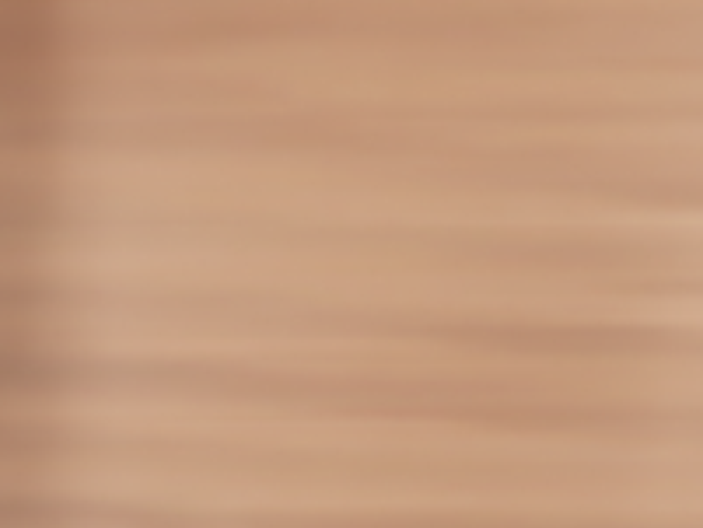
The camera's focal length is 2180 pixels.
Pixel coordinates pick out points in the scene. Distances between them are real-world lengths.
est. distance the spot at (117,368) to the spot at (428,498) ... 21 millimeters
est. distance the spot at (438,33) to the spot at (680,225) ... 19 millimeters
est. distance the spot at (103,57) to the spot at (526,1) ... 23 millimeters
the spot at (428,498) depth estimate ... 134 millimeters
